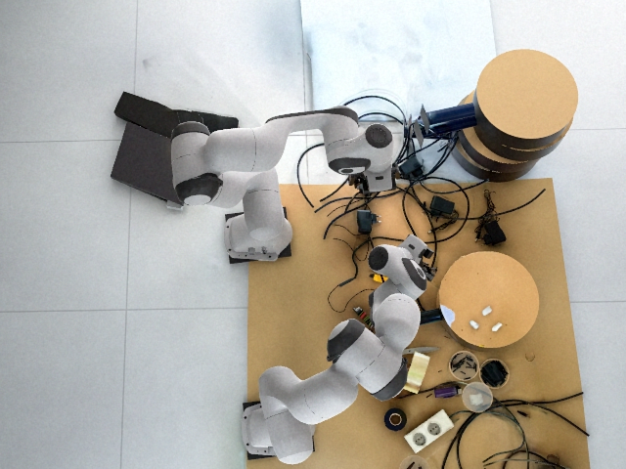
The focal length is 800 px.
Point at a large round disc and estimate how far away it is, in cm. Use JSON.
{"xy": [485, 281], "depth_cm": 248.4}
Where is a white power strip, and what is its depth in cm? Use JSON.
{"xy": [421, 442], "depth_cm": 239.2}
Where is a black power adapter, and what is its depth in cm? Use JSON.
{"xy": [362, 215], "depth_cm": 261.7}
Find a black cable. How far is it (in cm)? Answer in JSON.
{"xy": [546, 461], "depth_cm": 237.8}
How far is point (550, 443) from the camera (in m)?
2.403
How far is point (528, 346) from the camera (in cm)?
249.6
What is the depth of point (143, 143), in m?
2.715
